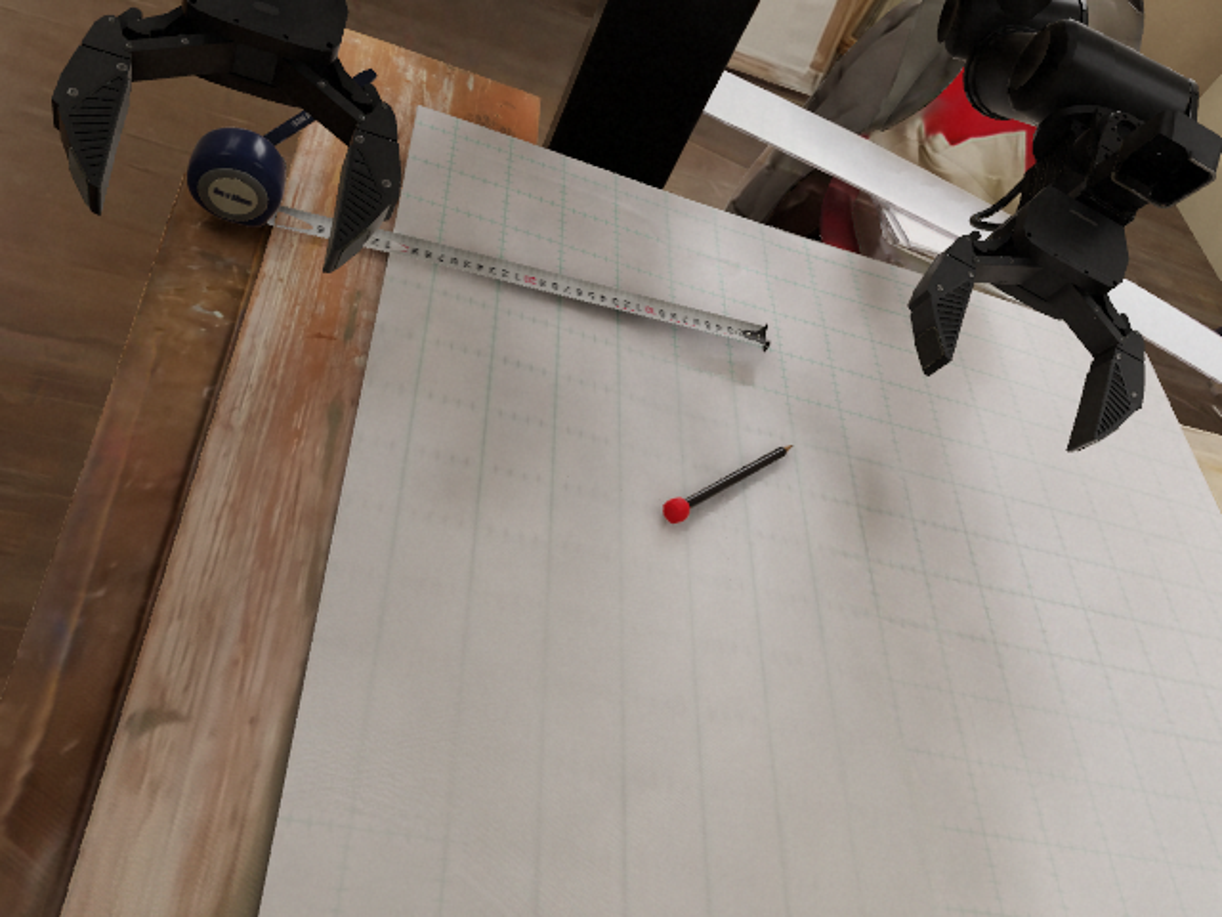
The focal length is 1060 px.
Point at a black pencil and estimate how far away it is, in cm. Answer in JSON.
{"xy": [770, 459], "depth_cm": 80.0}
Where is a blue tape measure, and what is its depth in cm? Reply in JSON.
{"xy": [226, 186], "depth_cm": 72.0}
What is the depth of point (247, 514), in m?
0.618
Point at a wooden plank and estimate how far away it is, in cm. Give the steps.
Pixel: (188, 786)
Endpoints: (168, 563), (318, 608)
Span in the image = √((318 − 168)² + (608 − 563)²) = 157 px
Real span ≈ 8.4 cm
Distance = focal length × real span ÷ span in the image = 1060 × 8.4 ÷ 157 = 56.7 cm
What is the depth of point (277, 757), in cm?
54.1
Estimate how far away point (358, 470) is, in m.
0.660
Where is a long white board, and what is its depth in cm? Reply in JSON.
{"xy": [927, 203], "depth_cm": 155.3}
